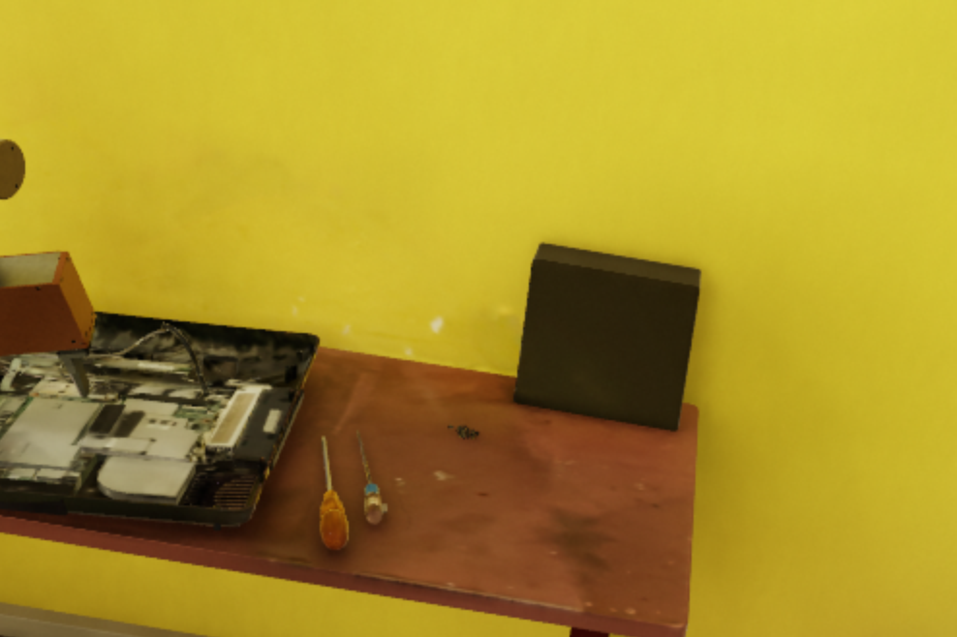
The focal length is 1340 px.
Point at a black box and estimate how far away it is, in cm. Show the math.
Position in the image: (582, 324)
Endpoints: (523, 322), (689, 350)
Apparent size = √((689 − 523)² + (350 − 322)²) = 168 px
Physical size ≈ 18.2 cm
Depth = focal length × physical size / apparent size = 1340 × 18.2 / 168 = 145.2 cm
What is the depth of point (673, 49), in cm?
141.3
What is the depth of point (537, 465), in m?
1.356
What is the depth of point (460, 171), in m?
1.488
